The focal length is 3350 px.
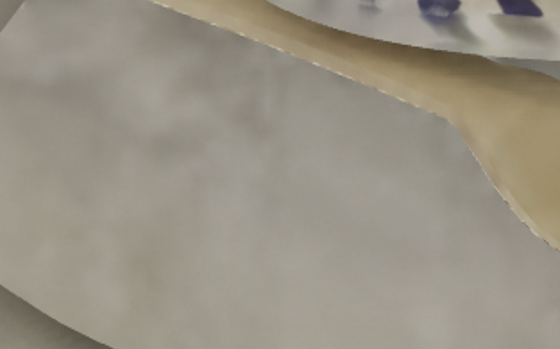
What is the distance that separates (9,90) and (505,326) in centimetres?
8.2

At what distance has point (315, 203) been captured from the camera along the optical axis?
0.51 metres

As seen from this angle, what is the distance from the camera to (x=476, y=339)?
1.605 ft

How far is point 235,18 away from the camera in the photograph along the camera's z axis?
0.46 metres

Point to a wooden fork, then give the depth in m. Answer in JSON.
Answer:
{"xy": [555, 174], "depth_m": 0.441}

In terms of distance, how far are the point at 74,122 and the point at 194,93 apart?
0.02 meters

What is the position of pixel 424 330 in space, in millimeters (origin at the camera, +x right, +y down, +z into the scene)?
(21, 23, 492)

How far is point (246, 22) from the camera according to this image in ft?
1.50

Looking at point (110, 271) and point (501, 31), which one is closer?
point (501, 31)

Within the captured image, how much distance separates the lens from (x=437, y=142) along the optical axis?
516 millimetres

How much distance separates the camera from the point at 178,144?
1.695 ft

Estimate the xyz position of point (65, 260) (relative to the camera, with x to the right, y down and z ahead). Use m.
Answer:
(-0.032, 0.013, 0.493)

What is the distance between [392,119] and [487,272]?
0.117 ft

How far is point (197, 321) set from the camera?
1.631 ft

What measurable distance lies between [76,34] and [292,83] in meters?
0.04

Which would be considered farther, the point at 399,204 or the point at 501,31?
the point at 399,204

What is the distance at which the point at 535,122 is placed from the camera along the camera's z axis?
0.44 meters
